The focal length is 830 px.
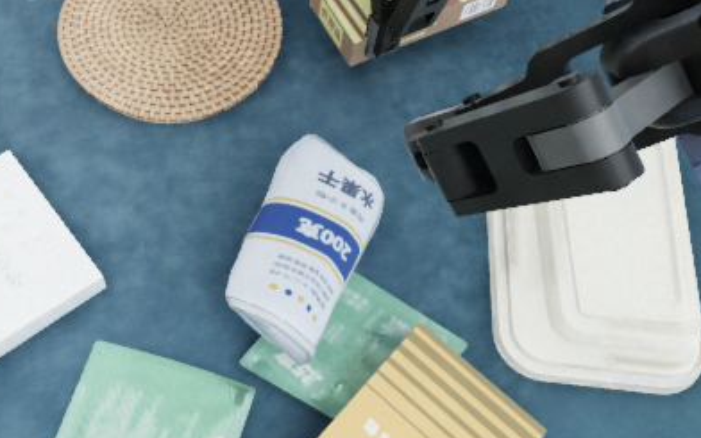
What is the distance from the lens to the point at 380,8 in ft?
1.649

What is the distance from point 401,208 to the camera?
543mm

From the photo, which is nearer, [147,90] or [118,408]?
[118,408]

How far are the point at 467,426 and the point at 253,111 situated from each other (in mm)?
250

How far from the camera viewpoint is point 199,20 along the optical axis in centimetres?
58.4

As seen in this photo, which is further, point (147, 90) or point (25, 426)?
point (147, 90)

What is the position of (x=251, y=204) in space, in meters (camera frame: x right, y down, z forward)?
(-0.064, -0.009, 0.530)

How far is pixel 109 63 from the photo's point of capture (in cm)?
55.8

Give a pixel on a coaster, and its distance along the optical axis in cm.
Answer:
(167, 18), 58.2 cm

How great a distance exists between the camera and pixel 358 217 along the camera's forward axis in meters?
0.477

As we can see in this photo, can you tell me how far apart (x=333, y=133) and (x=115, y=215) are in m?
0.155

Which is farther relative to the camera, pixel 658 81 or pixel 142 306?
pixel 142 306

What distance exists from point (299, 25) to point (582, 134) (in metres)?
0.441

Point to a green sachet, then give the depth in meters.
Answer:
(149, 421), 0.449 meters

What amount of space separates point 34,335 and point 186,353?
0.091 m

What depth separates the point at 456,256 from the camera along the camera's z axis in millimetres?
532

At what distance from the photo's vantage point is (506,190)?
0.212 metres

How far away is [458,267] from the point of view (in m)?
0.528

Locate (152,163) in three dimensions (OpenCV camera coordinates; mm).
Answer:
(-129, -36, 534)
